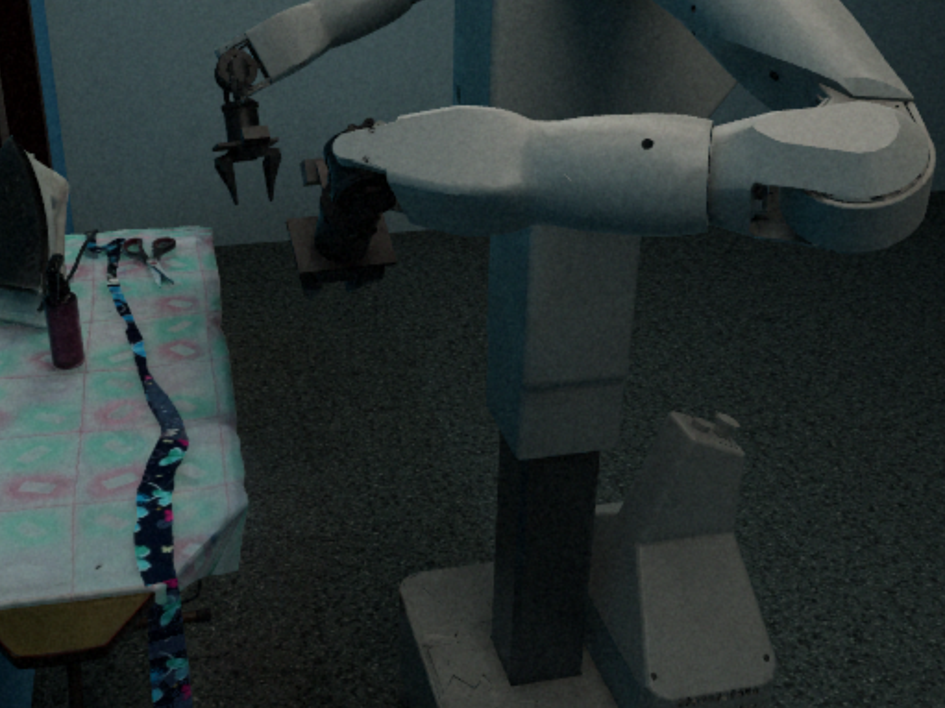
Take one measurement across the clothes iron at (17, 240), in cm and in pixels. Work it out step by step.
True size ≈ 24.7 cm
Opposite edges: (2, 323), (33, 156)
Apparent size = √((33 − 2)² + (323 − 156)²) = 170 px
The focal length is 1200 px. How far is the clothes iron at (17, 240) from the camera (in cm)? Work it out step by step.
Depth = focal length × true size ÷ apparent size = 1200 × 24.7 ÷ 170 = 174.4 cm
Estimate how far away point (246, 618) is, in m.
2.433
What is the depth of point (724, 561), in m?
1.873
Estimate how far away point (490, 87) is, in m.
1.442
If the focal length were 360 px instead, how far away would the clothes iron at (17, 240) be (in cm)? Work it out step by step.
Depth = focal length × true size ÷ apparent size = 360 × 24.7 ÷ 170 = 52.3 cm
